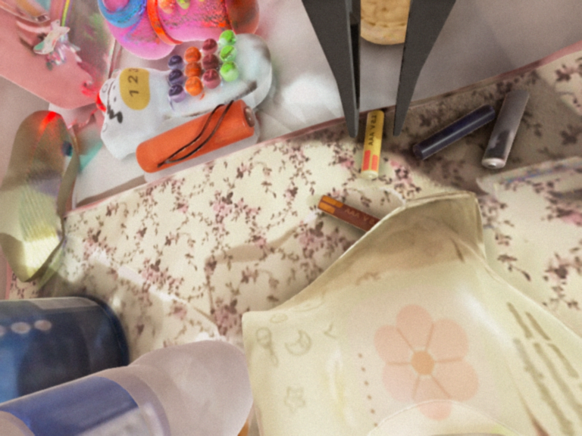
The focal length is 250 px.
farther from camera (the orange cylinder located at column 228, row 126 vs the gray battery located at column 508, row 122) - the orange cylinder
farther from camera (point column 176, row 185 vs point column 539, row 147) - point column 176, row 185
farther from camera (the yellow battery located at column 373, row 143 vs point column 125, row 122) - point column 125, row 122
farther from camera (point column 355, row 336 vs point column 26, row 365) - point column 26, row 365
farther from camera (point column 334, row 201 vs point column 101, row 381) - point column 334, row 201
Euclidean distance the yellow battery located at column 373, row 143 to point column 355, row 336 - 11 cm
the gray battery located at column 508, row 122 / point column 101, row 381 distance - 22 cm
